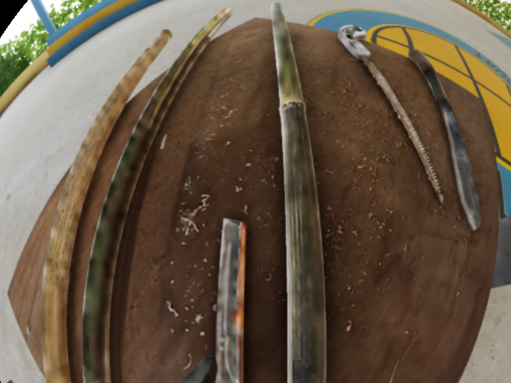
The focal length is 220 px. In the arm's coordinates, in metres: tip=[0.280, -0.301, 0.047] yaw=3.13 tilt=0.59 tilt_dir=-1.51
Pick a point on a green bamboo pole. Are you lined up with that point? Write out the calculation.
Green bamboo pole: pixel (308, 309)
Spot straight below the gripper: (263, 345)
Offset right in the image ~ 0.032 m
Offset up in the image ~ 0.029 m
Image right, in the arm's axes = (cos(yaw), sin(yaw)) = (cos(3.13), sin(3.13)) = (-1.000, 0.012)
Image up, in the arm's axes = (-sin(yaw), cos(yaw)) = (-0.012, -1.000)
Move = offset right * image right + offset up * image up = 0.032 * (-1.000, 0.012) + 0.029 * (-0.012, -1.000) = (-0.032, -0.029) m
New position = tip + move = (0.280, -0.301) + (-0.032, -0.029) = (0.248, -0.330) m
Length of the move = sqrt((-0.032)**2 + (-0.029)**2) = 0.043 m
Lined up (within 0.02 m)? 0.043 >= 0.02, so no
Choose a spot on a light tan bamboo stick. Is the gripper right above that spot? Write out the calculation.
Light tan bamboo stick: pixel (83, 160)
Spot straight below the gripper: (263, 345)
Offset right in the image ~ -0.225 m
Offset up in the image ~ 0.169 m
Image right, in the arm's axes = (cos(yaw), sin(yaw)) = (cos(3.13), sin(3.13)) = (-1.000, 0.012)
Image up, in the arm's axes = (-sin(yaw), cos(yaw)) = (-0.012, -1.000)
Move = offset right * image right + offset up * image up = -0.225 * (-1.000, 0.012) + 0.169 * (-0.012, -1.000) = (0.223, -0.172) m
New position = tip + move = (0.280, -0.301) + (0.223, -0.172) = (0.503, -0.473) m
Length of the move = sqrt(0.223**2 + (-0.172)**2) = 0.282 m
Lined up (within 0.02 m)? 0.282 >= 0.02, so no
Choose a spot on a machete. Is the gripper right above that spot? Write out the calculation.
Machete: pixel (429, 72)
Spot straight below the gripper: (263, 345)
Offset right in the image ~ 0.272 m
Offset up in the image ~ 0.354 m
Image right, in the arm's axes = (cos(yaw), sin(yaw)) = (cos(3.13), sin(3.13)) = (-1.000, 0.012)
Image up, in the arm's axes = (-sin(yaw), cos(yaw)) = (-0.012, -1.000)
Move = offset right * image right + offset up * image up = 0.272 * (-1.000, 0.012) + 0.354 * (-0.012, -1.000) = (-0.276, -0.351) m
New position = tip + move = (0.280, -0.301) + (-0.276, -0.351) = (0.004, -0.652) m
Length of the move = sqrt((-0.276)**2 + (-0.351)**2) = 0.447 m
Lined up (within 0.02 m)? 0.447 >= 0.02, so no
